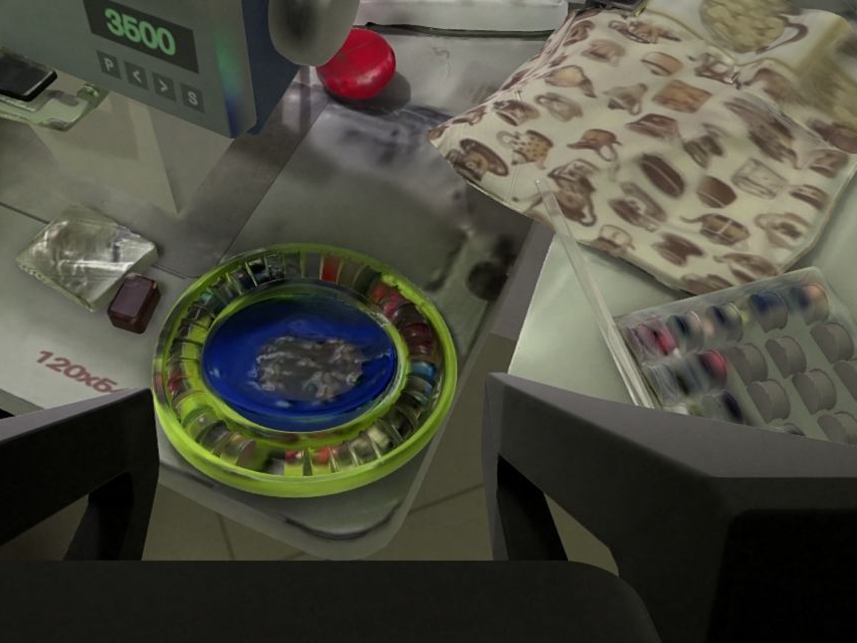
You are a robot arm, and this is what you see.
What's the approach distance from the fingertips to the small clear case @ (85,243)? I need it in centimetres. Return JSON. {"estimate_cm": 38.6}
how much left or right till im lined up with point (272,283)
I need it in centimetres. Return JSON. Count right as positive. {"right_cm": -4.6}
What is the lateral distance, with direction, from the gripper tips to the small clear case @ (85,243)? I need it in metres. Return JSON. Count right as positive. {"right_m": -0.160}
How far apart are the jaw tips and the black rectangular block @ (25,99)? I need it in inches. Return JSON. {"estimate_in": 14.8}
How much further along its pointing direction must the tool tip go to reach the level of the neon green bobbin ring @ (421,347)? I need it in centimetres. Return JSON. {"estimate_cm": 31.7}
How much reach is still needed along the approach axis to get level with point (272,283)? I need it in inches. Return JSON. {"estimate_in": 13.9}
